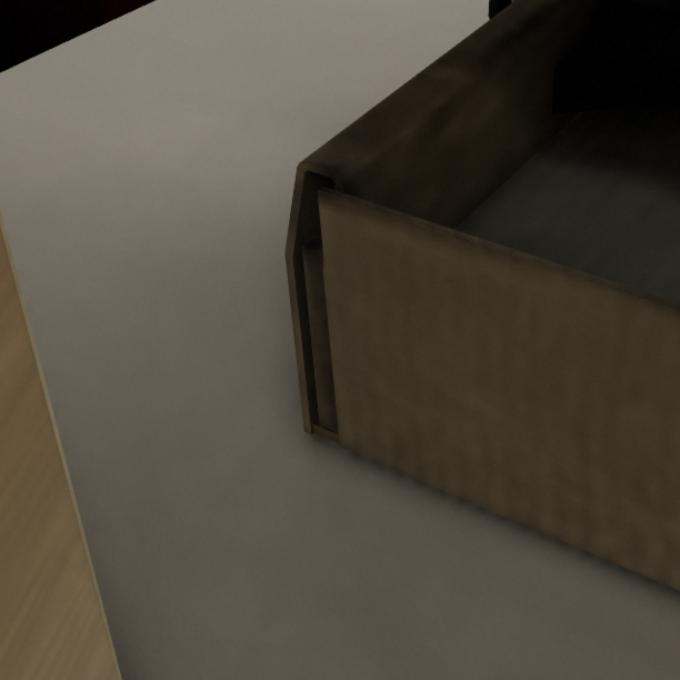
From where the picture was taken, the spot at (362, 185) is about 16.1 cm away.
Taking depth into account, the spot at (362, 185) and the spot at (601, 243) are 3.9 cm apart.
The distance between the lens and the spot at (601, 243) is 17.9 cm.
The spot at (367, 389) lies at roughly 16.9 cm from the camera.
